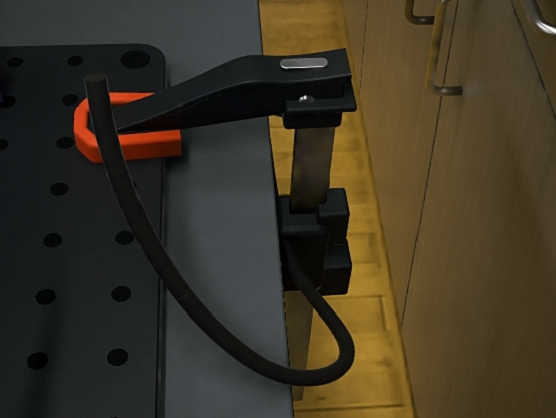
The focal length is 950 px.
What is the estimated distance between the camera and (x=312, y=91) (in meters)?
0.36

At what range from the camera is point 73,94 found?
1.291 feet

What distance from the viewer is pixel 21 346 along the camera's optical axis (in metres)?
0.31

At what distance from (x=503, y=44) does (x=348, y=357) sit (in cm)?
41.7

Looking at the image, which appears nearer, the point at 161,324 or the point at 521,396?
the point at 161,324

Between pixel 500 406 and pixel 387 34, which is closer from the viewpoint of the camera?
pixel 500 406

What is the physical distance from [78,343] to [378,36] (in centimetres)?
101.2

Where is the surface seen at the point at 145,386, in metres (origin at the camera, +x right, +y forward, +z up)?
(-0.042, 0.299, -0.055)

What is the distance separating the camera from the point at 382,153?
1.27 meters

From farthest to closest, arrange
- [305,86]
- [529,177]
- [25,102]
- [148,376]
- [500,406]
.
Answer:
[500,406] → [529,177] → [25,102] → [305,86] → [148,376]

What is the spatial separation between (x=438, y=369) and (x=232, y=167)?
639 millimetres

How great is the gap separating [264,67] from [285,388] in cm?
11.9

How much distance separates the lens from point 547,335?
0.62 m

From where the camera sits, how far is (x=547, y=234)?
0.61 meters

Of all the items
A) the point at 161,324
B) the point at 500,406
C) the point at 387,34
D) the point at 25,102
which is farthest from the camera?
the point at 387,34

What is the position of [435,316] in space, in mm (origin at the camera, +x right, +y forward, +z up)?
(160, 974, -109)

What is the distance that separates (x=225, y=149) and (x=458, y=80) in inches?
19.09

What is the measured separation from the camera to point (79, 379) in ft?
0.99

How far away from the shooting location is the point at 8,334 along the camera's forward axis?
312 millimetres

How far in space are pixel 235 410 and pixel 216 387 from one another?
11mm

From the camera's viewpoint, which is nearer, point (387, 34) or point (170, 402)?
point (170, 402)

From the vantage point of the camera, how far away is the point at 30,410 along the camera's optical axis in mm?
293

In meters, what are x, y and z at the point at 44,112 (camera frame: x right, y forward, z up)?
(-0.094, 0.386, 0.039)
